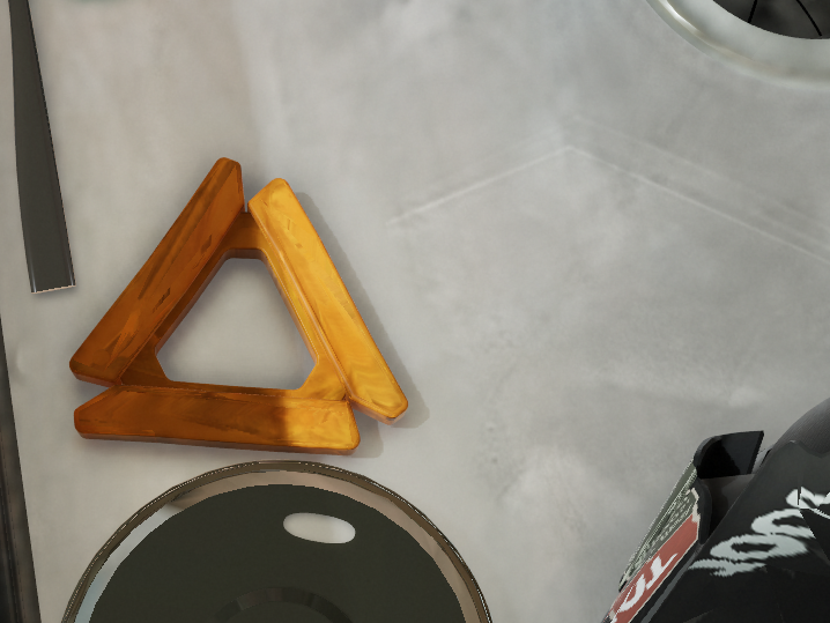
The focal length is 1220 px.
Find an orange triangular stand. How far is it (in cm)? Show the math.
Location: (313, 279)
Edges: (234, 448), (251, 199)
Size in pixels = sqrt((251 - 234)**2 + (448 - 199)**2) = 250 px
Real size ~ 6.9 cm
Depth = focal length * real size / size in pixels = 1220 * 6.9 / 250 = 33.7 cm
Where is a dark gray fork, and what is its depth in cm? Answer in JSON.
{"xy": [41, 182], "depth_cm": 33.4}
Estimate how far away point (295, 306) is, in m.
0.327
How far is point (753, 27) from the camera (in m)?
0.374
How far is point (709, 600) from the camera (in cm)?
21.3
